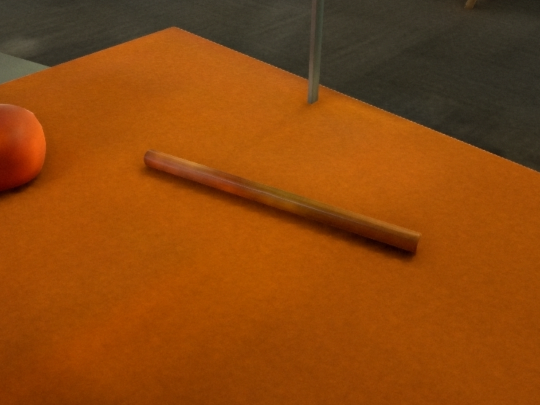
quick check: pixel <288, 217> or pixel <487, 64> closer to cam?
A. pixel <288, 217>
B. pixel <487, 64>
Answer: A
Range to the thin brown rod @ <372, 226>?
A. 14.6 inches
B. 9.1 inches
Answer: B
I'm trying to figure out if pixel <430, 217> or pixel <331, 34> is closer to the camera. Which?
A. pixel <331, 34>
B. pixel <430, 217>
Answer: B
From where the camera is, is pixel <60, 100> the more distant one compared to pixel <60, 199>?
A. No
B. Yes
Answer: B
